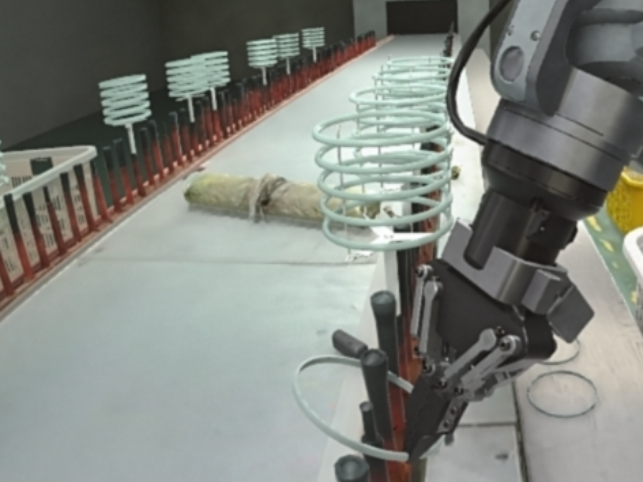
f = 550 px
the point at (496, 63) depth estimate:
234 millimetres
the point at (496, 63) → the wrapped roll located at (270, 185) length:
799 millimetres
the wrapped roll located at (270, 185) depth (from camera):
1013 millimetres
the loose ring located at (303, 405) observed depth:
331 millimetres
camera depth of the point at (165, 281):
854 millimetres
the point at (523, 418) minus the coil located at (408, 243) depth:
328 millimetres
range to the point at (590, 85):
216 millimetres
the point at (279, 466) range from camera:
480 millimetres
